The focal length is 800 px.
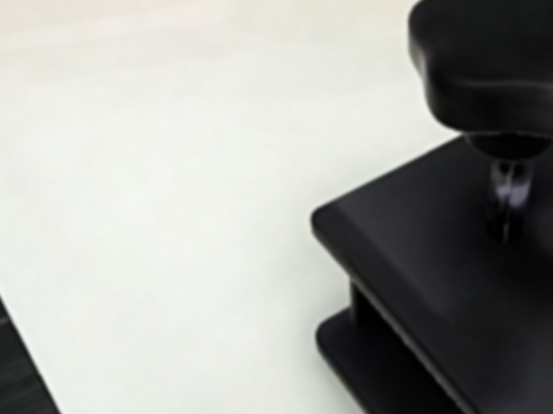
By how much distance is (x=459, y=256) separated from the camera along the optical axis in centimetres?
18.9

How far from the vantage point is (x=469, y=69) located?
0.14 metres

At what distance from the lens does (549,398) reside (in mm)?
161

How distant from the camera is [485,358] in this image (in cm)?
16.9

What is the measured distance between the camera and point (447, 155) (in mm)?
213

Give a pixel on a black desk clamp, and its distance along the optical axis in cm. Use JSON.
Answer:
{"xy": [501, 374], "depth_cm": 16.6}

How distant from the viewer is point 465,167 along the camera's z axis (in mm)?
209

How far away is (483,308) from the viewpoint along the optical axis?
178 mm
